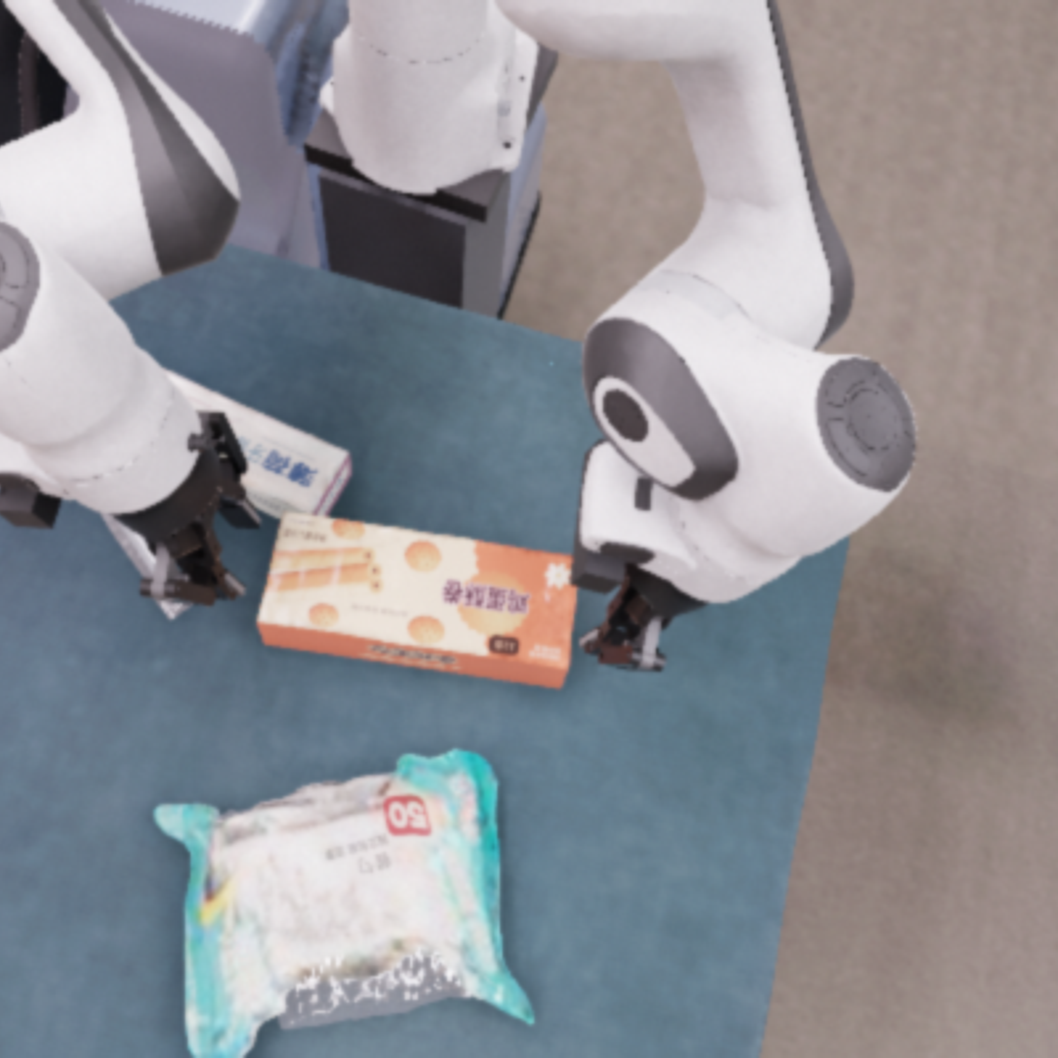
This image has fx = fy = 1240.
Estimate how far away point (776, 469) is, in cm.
63.2
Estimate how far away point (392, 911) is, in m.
0.823
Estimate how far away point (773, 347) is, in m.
0.635
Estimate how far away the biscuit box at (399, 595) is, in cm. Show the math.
Real span ≈ 22.4 cm
Edge pixels: (268, 576), (573, 622)
Span in the image = √((573 − 268)² + (622 − 576)²) = 308 px
Depth = focal length × real span ÷ span in the image = 1240 × 22.4 ÷ 308 = 90.2 cm
